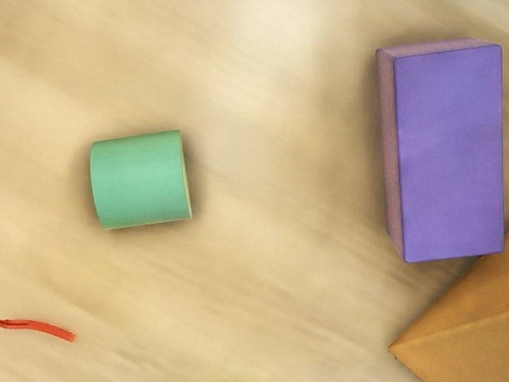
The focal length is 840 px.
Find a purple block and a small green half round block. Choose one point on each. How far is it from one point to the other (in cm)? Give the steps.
Purple block: pixel (437, 222), depth ≈ 30.2 cm
Small green half round block: pixel (145, 195), depth ≈ 32.6 cm
Difference in the image plane ≈ 10.7 cm
Depth difference = 32.6 - 30.2 = 2.4 cm
Distance = √(difference in the image plane² + depth difference²) = √(10.7² + 2.4²) = 11.0 cm
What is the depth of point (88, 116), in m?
0.337
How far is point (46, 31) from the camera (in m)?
0.329
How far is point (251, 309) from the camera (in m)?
0.356
